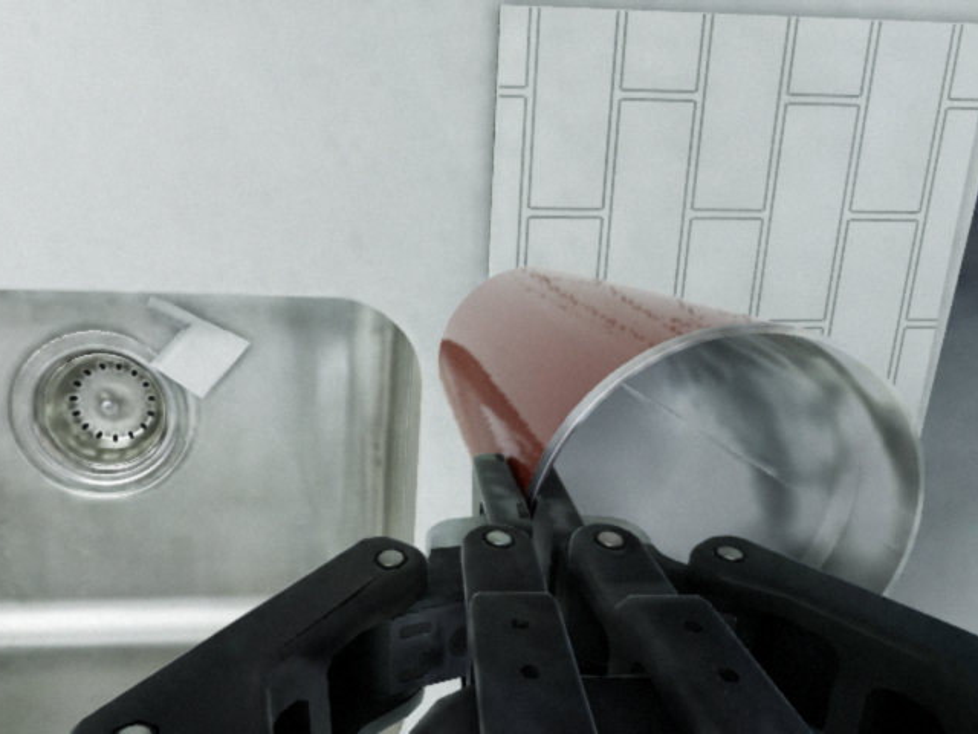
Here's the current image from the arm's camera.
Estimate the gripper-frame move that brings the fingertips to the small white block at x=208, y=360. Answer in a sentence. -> The hand-frame displacement from the fingertips to the small white block at x=208, y=360 is 143 mm to the left, 54 mm down and 306 mm forward.
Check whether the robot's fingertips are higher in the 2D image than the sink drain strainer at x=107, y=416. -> No.
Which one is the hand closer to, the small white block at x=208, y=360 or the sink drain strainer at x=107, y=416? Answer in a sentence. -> For the small white block at x=208, y=360 versus the sink drain strainer at x=107, y=416, the item nearer the tool tip is the small white block.
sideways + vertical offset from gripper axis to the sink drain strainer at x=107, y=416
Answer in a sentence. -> In the end effector's frame, pointing the fingers straight at the sink drain strainer at x=107, y=416 calls for a shift of 223 mm to the left and 103 mm down.
